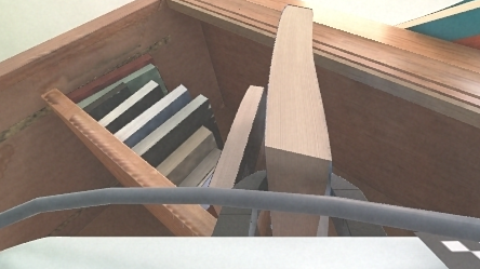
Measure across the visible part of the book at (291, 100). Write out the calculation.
True size ~ 3.1 cm
Edges: (265, 100), (321, 100)
Size in the image = 321 - 265 = 56 px
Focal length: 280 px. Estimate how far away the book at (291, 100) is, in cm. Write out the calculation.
Depth = focal length * true size / size in the image = 280 * 3.1 / 56 = 15.5 cm
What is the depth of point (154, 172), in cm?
32.9
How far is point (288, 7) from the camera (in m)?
0.233
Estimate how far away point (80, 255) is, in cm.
8.9
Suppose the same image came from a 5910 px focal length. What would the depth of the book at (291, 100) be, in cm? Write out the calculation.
Depth = focal length * true size / size in the image = 5910 * 3.1 / 56 = 327.2 cm
